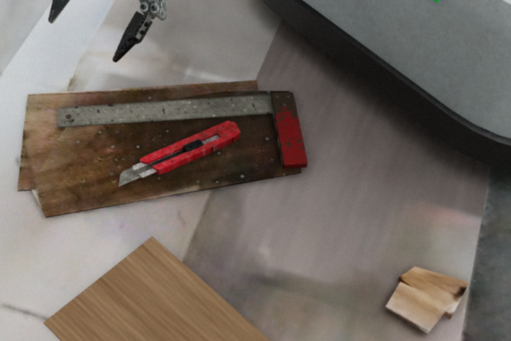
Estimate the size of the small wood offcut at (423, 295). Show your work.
Actual size ≈ 6.4 cm
Endpoints: (399, 284), (454, 311)
Size in the image = sqrt((454 - 399)^2 + (311 - 284)^2) = 61 px
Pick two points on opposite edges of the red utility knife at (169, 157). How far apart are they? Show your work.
Actual size ≈ 16.1 cm
Endpoints: (119, 179), (239, 128)
Size in the image = sqrt((239 - 119)^2 + (179 - 128)^2) = 130 px
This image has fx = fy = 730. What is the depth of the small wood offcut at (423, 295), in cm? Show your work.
Depth = focal length * actual size / size in the image = 730 * 6.4 / 61 = 76.6 cm
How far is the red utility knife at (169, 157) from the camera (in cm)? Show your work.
Depth = focal length * actual size / size in the image = 730 * 16.1 / 130 = 90.4 cm
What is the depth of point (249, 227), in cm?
84.6
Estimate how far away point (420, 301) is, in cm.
78.7
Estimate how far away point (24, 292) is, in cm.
79.2
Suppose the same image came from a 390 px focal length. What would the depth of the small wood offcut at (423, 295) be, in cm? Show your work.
Depth = focal length * actual size / size in the image = 390 * 6.4 / 61 = 40.9 cm
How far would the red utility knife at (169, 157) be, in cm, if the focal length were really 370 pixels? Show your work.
Depth = focal length * actual size / size in the image = 370 * 16.1 / 130 = 45.8 cm
